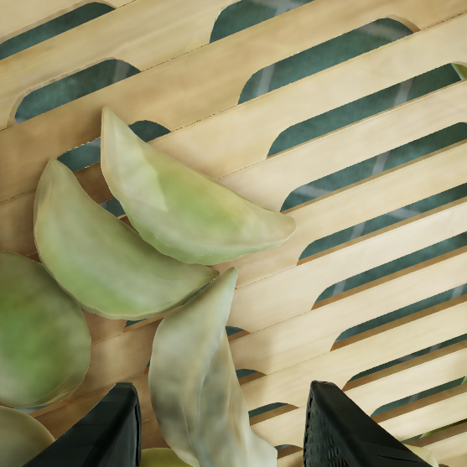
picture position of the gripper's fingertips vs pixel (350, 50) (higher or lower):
lower
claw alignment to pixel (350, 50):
right: 37 mm, up: 88 mm
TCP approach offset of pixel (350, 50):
42 mm
